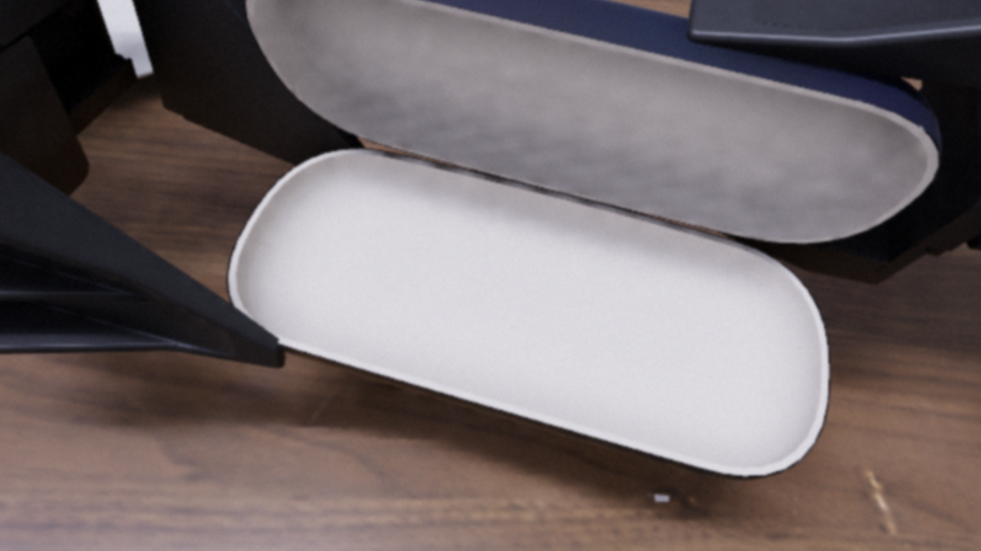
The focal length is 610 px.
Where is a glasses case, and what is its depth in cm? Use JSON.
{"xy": [563, 297], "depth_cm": 18.4}
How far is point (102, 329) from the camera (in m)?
0.15
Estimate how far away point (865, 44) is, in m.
0.11
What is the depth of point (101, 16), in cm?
18.2
